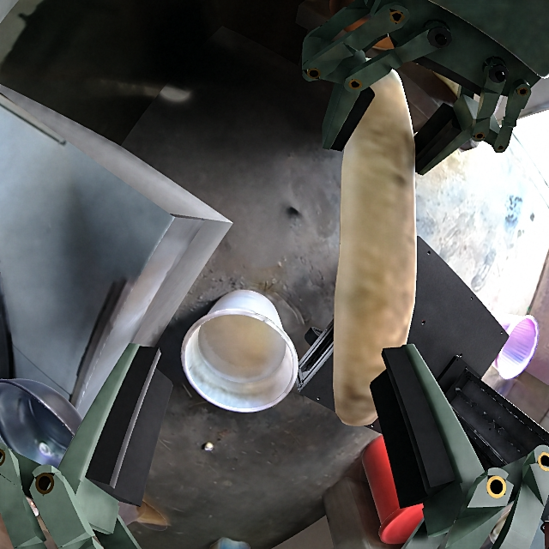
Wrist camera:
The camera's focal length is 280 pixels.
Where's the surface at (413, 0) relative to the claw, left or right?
right
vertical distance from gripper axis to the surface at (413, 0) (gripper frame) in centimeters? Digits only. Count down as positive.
-13
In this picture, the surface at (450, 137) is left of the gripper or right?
right
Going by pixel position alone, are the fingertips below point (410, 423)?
no
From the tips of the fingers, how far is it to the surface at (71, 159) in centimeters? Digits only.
33
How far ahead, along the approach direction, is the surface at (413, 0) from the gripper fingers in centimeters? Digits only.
3
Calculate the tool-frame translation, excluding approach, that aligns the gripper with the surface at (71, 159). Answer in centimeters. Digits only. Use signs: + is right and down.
[-24, -6]
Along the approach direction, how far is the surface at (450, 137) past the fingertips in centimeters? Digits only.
8
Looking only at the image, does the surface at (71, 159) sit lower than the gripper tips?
no
